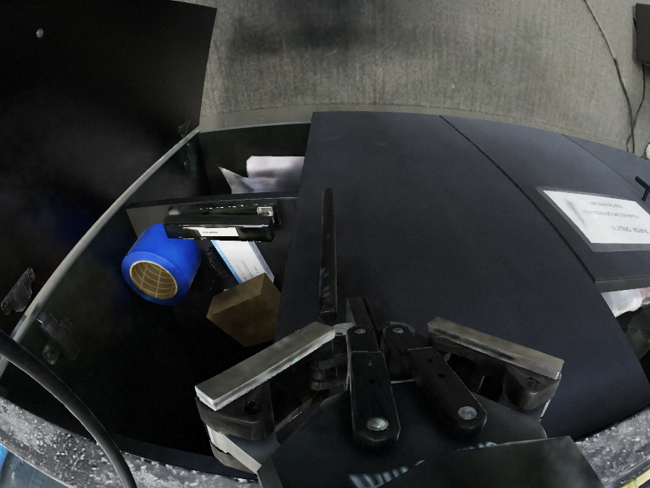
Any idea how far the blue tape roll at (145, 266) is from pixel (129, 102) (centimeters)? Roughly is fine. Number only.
26
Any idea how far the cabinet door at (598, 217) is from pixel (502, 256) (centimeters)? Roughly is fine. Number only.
24
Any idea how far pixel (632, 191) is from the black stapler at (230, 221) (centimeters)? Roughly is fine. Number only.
76
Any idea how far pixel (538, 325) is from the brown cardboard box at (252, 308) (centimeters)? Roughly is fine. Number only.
38
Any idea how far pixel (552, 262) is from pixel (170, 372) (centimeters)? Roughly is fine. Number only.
65
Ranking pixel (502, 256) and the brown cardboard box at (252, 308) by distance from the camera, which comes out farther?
brown cardboard box at (252, 308)
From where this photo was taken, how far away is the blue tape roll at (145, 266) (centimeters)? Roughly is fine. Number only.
45
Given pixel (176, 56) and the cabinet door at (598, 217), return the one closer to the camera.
cabinet door at (598, 217)
